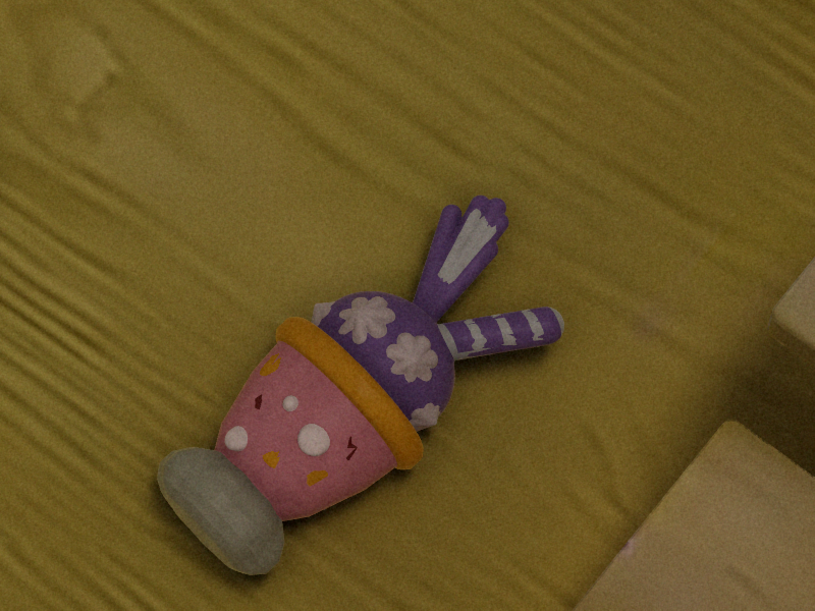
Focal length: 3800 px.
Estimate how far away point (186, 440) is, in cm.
92.7
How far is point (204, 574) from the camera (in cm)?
91.4
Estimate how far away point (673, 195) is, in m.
0.948
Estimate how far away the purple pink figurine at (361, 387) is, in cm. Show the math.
Physical size ≈ 4.3 cm
Edges: (311, 319), (416, 463)
Size in the image = √((416 − 311)² + (463 − 319)²) = 178 px
Depth = focal length × physical size / size in the image = 3800 × 4.3 / 178 = 91.8 cm
